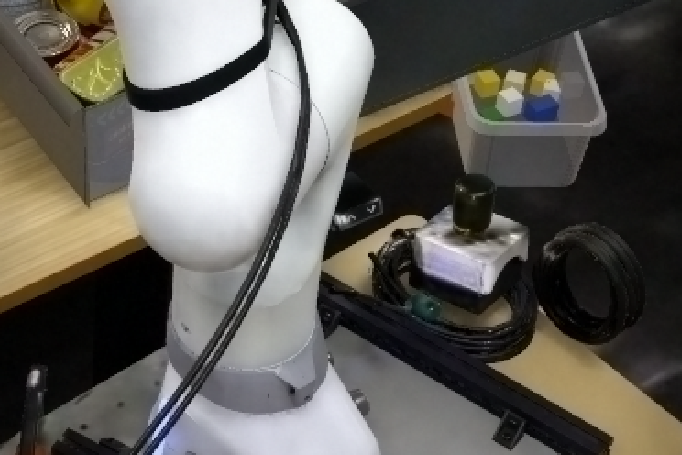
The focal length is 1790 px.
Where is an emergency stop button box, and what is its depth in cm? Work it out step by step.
Location: (486, 259)
Edges: (432, 216), (511, 286)
Apparent span = √((511 - 432)² + (286 - 216)²) = 106 px
True span ≈ 9.4 cm
Depth = focal length × true span / apparent span = 1790 × 9.4 / 106 = 158.7 cm
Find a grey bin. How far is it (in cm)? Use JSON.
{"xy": [68, 134], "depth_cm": 162.6}
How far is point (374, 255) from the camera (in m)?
1.643
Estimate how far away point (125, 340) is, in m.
2.259
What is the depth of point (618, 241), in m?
1.529
